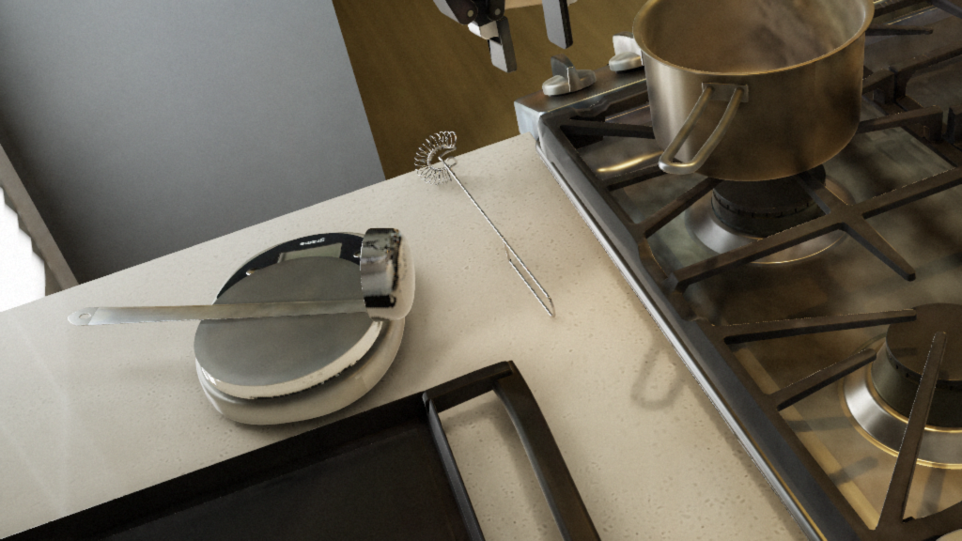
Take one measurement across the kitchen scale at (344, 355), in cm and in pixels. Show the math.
Actual span ≈ 14.5 cm
Edge pixels: (197, 374), (390, 364)
Apparent span = √((390 − 197)² + (374 − 364)²) = 193 px
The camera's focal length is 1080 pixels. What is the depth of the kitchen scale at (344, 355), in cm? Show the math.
Distance from the camera = focal length × actual span / apparent span = 1080 × 14.5 / 193 = 81.1 cm
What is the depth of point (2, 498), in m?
0.775
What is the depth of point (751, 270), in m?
0.856
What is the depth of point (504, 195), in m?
0.944
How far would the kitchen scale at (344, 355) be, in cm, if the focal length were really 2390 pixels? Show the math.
Distance from the camera = focal length × actual span / apparent span = 2390 × 14.5 / 193 = 179.6 cm
